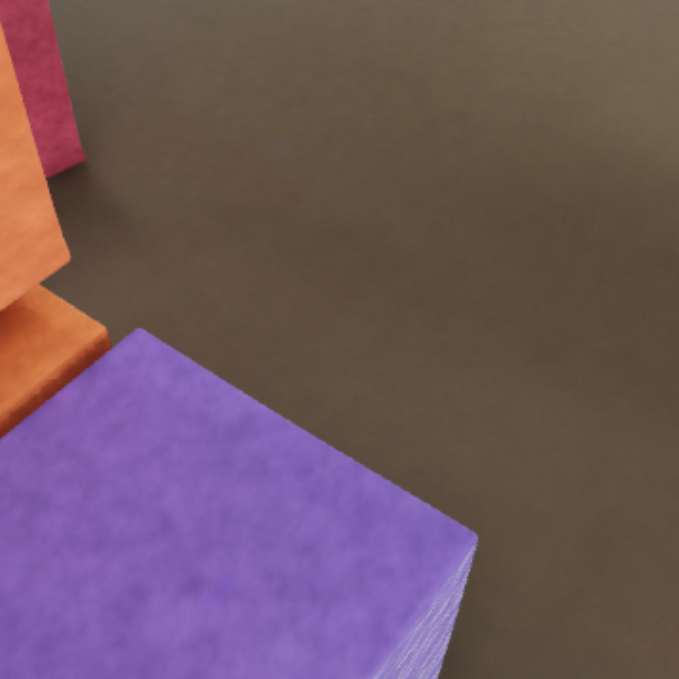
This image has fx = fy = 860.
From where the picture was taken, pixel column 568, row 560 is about 0.18m away.
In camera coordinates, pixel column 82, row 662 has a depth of 0.10m.
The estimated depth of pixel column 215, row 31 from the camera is 0.31m.
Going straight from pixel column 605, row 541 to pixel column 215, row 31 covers 0.23m.
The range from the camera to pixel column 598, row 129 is 0.28m.
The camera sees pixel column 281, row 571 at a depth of 0.11m.
